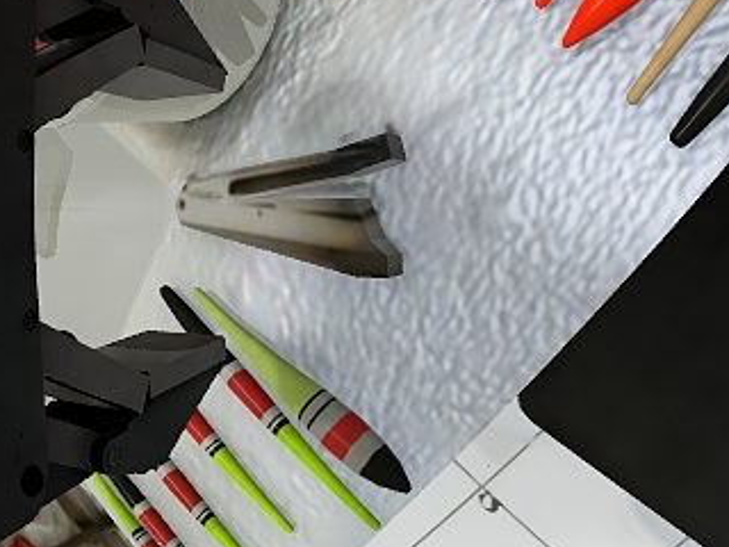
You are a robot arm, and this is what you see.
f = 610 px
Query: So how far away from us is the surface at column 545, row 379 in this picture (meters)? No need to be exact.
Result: Approx. 0.67 m
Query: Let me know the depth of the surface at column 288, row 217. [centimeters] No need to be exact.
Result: Approx. 20 cm
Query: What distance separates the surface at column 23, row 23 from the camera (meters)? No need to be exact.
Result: Approx. 0.07 m
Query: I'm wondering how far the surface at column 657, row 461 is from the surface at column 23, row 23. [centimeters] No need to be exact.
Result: Approx. 70 cm
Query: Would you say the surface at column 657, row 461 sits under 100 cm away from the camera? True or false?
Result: True
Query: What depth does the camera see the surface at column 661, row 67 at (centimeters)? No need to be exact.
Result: Approx. 15 cm
